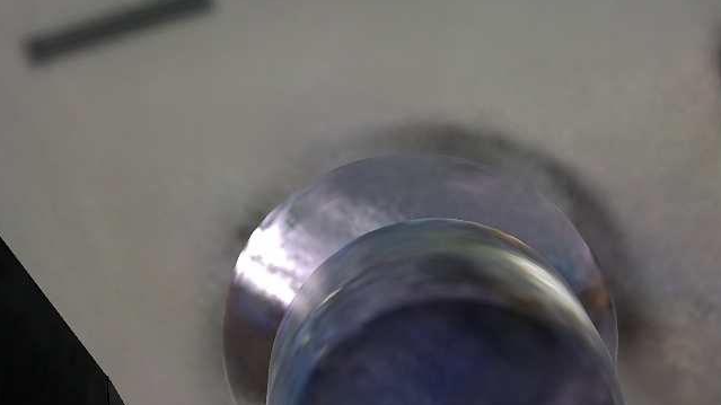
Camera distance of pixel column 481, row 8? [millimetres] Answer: Approximately 125 mm.
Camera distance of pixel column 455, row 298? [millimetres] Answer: Approximately 98 mm.
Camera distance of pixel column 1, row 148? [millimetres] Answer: Approximately 128 mm.
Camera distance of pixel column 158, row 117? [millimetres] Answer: Approximately 128 mm.
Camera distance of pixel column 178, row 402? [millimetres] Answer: Approximately 137 mm.
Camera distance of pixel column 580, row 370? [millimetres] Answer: Approximately 99 mm.
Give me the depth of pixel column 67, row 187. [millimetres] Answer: It's about 130 mm away.
